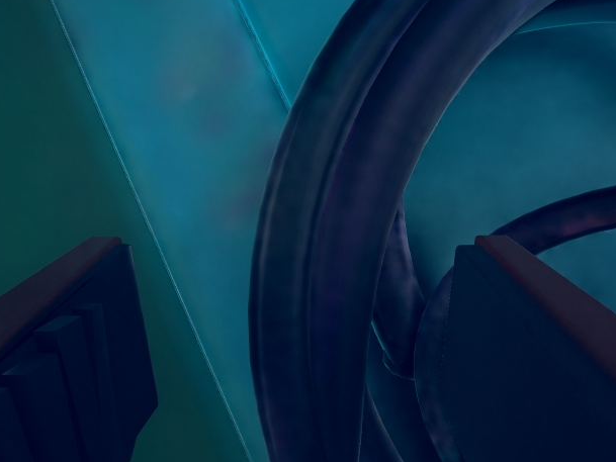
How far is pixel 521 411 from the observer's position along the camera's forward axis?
0.133 feet

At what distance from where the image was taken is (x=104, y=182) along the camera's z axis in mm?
136

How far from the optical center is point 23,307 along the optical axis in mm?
42

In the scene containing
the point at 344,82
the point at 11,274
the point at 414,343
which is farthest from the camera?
the point at 11,274

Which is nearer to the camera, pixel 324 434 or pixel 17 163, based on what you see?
pixel 324 434

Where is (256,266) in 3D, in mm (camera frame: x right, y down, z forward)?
(-7, 5, 61)

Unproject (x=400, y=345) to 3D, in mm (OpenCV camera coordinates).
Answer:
(24, 29, 111)

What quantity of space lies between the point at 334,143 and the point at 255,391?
0.121ft

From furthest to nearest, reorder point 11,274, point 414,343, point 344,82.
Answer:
point 11,274 > point 414,343 > point 344,82

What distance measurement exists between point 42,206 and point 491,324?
5.33 inches

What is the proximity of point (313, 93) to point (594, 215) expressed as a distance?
0.055 m

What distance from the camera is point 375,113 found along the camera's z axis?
0.058 m

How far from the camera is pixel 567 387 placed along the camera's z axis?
3.3cm

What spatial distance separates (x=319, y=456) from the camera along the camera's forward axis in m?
0.061

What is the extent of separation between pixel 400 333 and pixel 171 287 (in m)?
0.069

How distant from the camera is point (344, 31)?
0.194ft

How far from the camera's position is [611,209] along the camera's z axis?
75 millimetres

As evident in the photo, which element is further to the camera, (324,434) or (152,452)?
(152,452)

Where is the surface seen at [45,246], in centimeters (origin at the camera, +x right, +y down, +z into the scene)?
(-8.0, 0.5, 13.4)

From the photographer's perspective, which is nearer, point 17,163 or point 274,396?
point 274,396

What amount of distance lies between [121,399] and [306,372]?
0.024 m

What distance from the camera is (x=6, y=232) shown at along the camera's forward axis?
13.4cm
